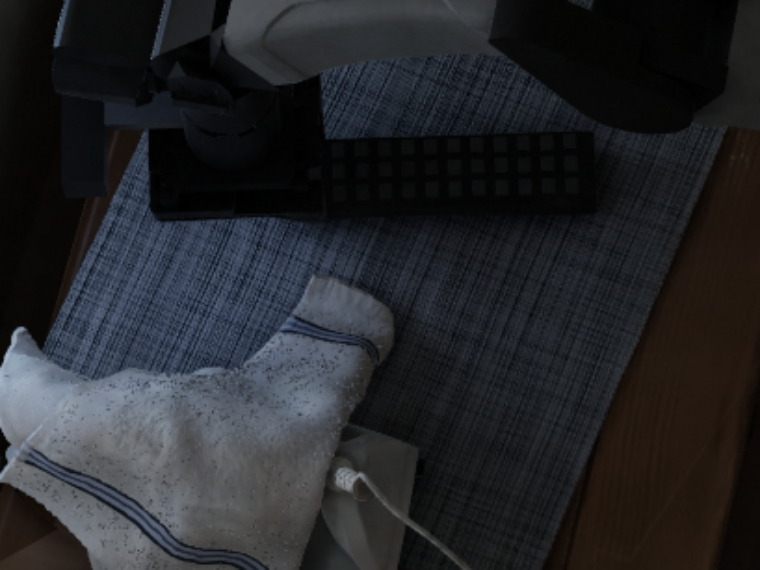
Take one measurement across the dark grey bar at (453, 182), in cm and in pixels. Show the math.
Actual size ≈ 4.8 cm
Edge pixels: (452, 135), (454, 215)
Size in pixels = sqrt((454 - 452)^2 + (215 - 135)^2) = 80 px
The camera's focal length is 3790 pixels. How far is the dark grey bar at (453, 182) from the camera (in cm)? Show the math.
Depth = focal length * actual size / size in pixels = 3790 * 4.8 / 80 = 227.4 cm
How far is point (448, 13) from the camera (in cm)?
193.7
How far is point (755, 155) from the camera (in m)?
2.307
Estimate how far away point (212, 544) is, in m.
2.144
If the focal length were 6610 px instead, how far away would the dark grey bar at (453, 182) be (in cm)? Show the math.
Depth = focal length * actual size / size in pixels = 6610 * 4.8 / 80 = 396.6 cm
